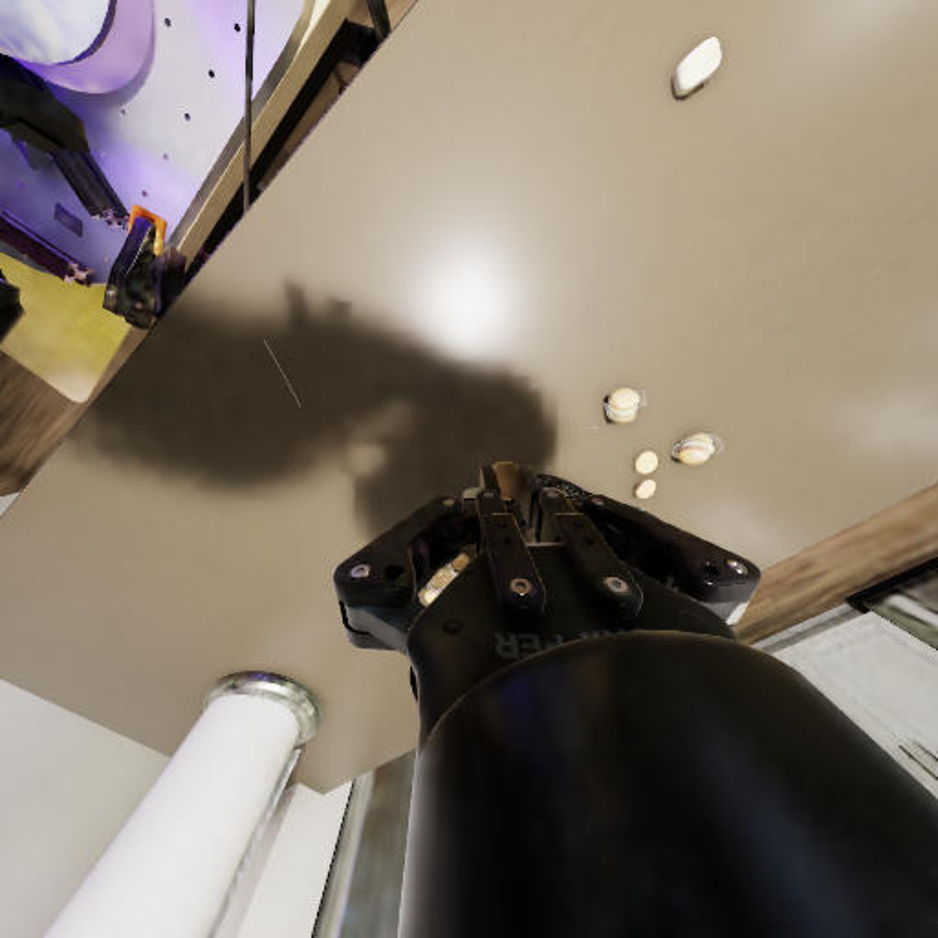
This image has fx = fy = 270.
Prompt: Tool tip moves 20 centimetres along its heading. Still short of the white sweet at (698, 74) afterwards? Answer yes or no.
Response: No

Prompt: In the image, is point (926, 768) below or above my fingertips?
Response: Below

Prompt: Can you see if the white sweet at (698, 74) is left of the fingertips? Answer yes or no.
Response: No

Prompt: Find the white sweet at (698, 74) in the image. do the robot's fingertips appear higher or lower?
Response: Lower

